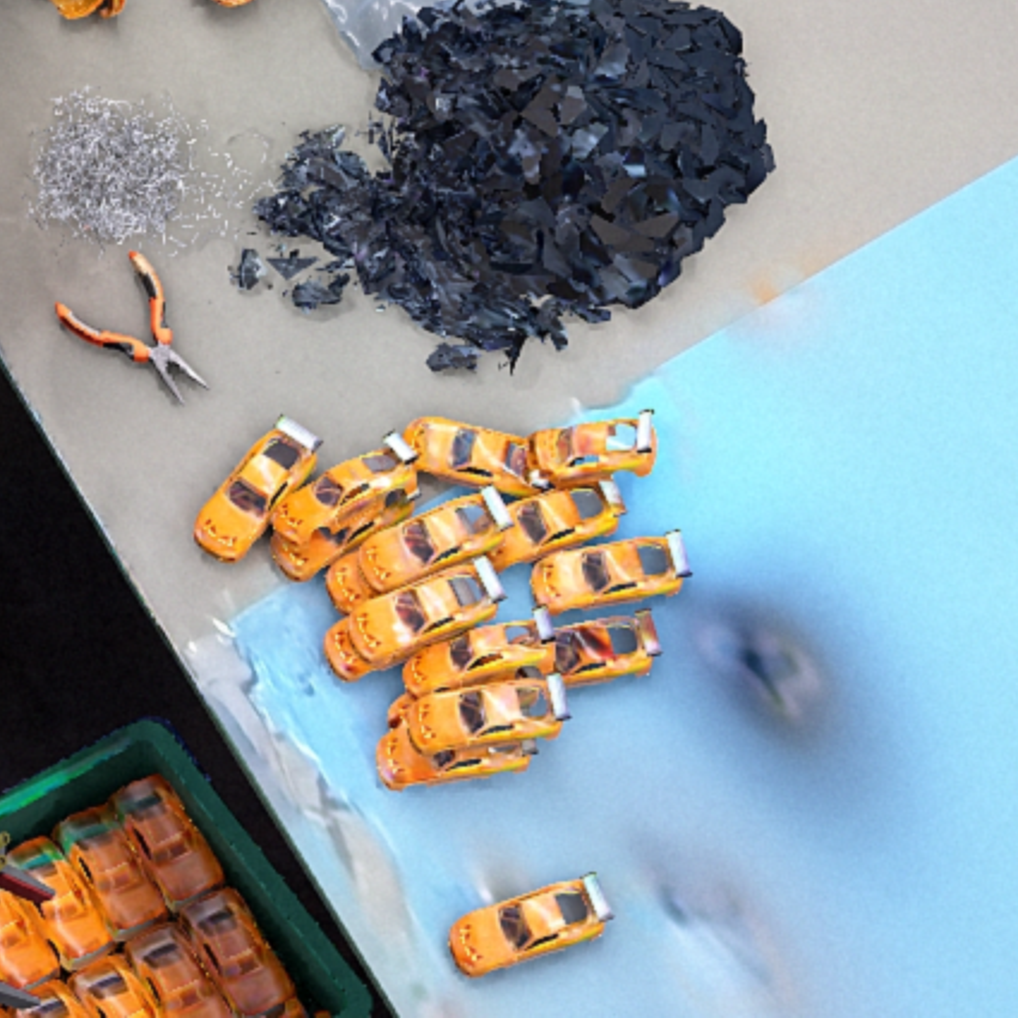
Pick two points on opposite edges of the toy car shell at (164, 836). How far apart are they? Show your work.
Physical size ≈ 12.4 cm
Edges: (132, 781), (201, 897)
Size in pixels = √((201 - 132)² + (897 - 781)²) = 135 px
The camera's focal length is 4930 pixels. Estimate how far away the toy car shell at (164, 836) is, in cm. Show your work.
Depth = focal length · physical size / size in pixels = 4930 · 12.4 / 135 = 452.8 cm
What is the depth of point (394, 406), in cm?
431.3
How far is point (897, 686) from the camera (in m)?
4.24
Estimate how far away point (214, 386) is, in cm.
430.6
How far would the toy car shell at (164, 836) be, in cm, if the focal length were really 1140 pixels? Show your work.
Depth = focal length · physical size / size in pixels = 1140 · 12.4 / 135 = 104.7 cm
